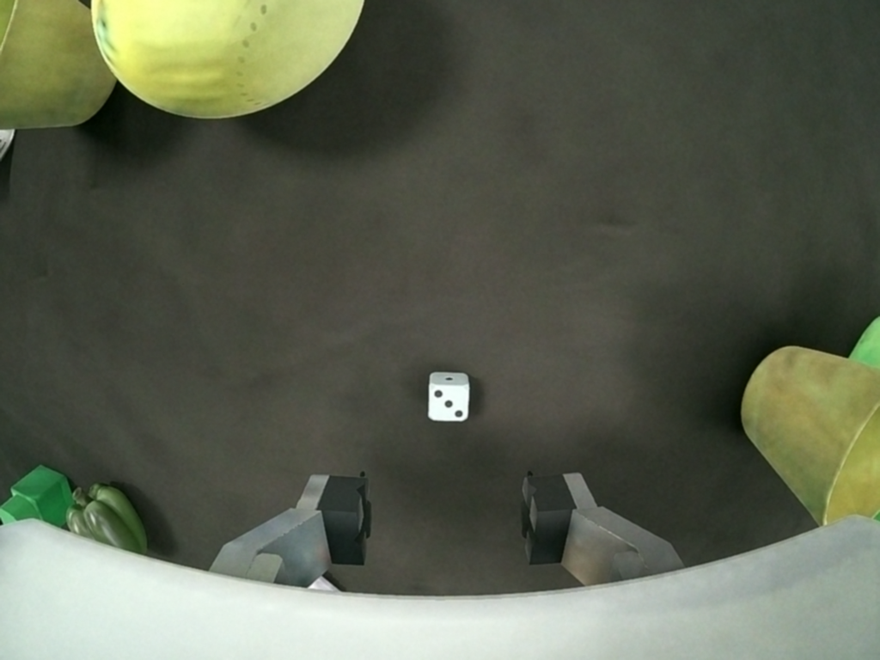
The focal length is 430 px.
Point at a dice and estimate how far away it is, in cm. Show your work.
Location: (450, 400)
Endpoints: (449, 372), (449, 420)
Apparent size = 420 - 372 = 48 px
True size ≈ 2.0 cm
Depth = focal length × true size / apparent size = 430 × 2.0 / 48 = 17.9 cm
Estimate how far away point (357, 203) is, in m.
0.16
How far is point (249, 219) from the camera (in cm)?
16.4
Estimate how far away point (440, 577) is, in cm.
21.3
